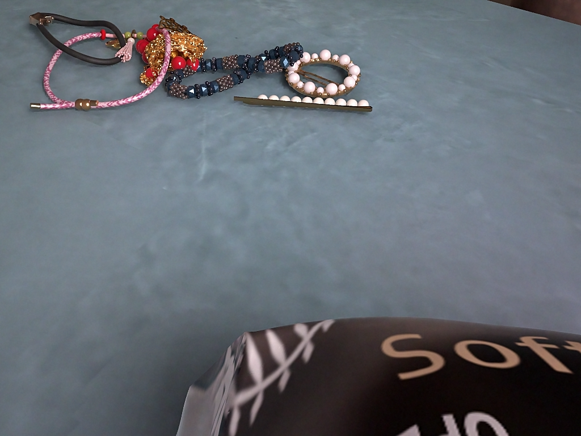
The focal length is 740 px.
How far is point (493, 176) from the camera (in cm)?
33.2
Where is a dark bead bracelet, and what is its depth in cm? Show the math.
Location: (273, 66)
Edge pixels: (168, 89), (300, 45)
Span in the image = √((300 - 168)² + (89 - 45)²) = 139 px
True span ≈ 7.2 cm
Depth = focal length × true span / span in the image = 740 × 7.2 / 139 = 38.3 cm
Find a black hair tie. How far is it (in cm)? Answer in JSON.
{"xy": [46, 18], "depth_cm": 40.9}
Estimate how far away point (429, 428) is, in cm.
12.7
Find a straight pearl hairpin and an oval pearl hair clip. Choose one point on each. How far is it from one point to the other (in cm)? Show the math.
Straight pearl hairpin: pixel (262, 101), depth ≈ 36.4 cm
Oval pearl hair clip: pixel (335, 92), depth ≈ 36.9 cm
Offset in the image plane ≈ 3.7 cm
Depth offset = 36.9 - 36.4 = 0.5 cm
Total distance = √(offset in the image plane² + depth offset²) = √(3.7² + 0.5²) = 3.7 cm
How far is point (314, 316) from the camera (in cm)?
26.9
